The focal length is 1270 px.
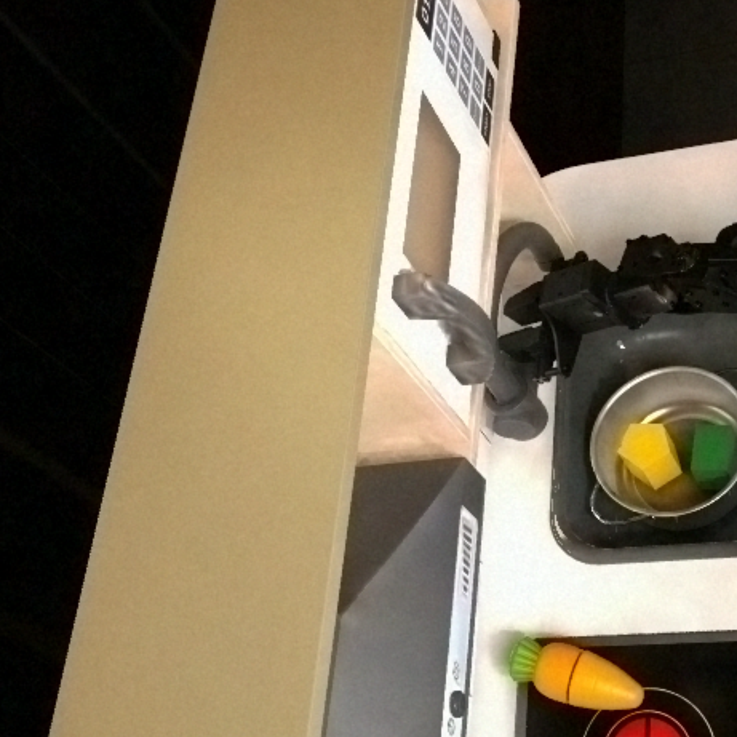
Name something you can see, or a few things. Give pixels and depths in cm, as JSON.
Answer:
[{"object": "carrot", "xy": [603, 686], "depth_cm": 81.9}, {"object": "yellow block", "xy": [656, 466], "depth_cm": 93.7}, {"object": "green block", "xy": [720, 450], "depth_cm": 91.6}]

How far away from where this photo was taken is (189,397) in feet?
1.94

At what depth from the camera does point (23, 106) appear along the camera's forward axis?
168.5 centimetres

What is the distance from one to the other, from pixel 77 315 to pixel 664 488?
38.80 inches

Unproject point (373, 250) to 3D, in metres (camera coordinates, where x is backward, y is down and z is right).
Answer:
(-0.587, -0.054, 0.003)

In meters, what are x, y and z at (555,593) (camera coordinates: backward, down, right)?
(-0.902, 0.161, 0.134)

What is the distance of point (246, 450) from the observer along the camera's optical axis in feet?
1.85

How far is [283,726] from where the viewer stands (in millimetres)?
491

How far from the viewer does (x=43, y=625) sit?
65.49 inches

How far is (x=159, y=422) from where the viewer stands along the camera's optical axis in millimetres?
593

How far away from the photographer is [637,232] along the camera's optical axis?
101.7cm

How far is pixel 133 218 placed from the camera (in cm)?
188.3
